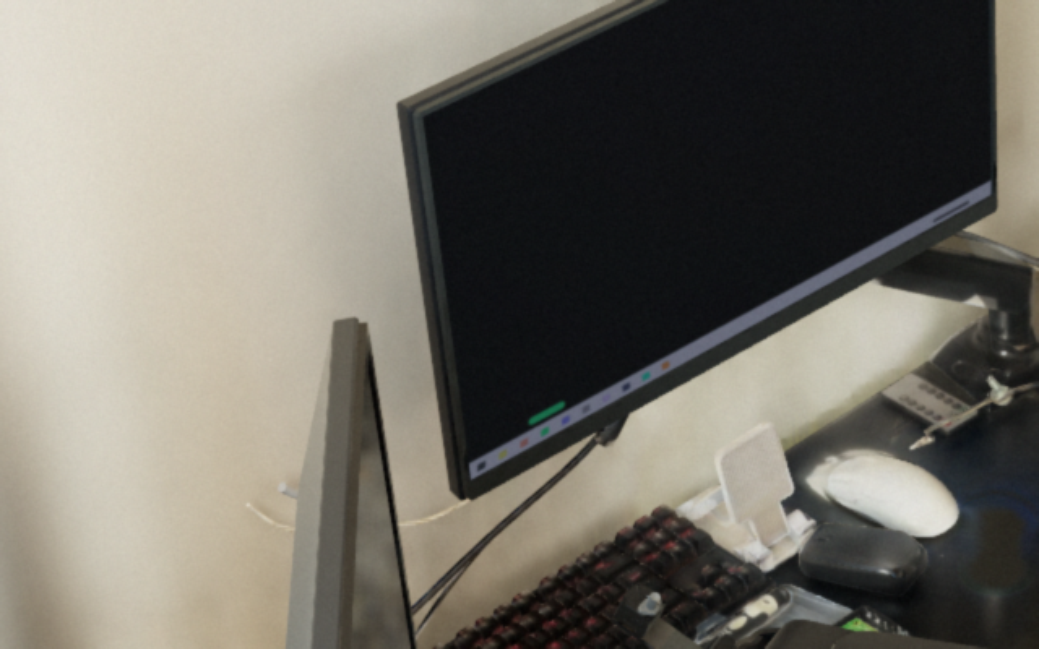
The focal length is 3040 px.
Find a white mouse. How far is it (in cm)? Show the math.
Position in the image: (905, 492)
Opposite edges: (836, 467), (955, 520)
Span in pixels = √((955 − 836)² + (520 − 467)²) = 130 px
True span ≈ 11.0 cm
Distance from the camera = focal length × true span ÷ span in pixels = 3040 × 11.0 ÷ 130 = 257.2 cm
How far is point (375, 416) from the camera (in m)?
1.898
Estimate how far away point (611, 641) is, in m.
2.303
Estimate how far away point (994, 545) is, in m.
2.406
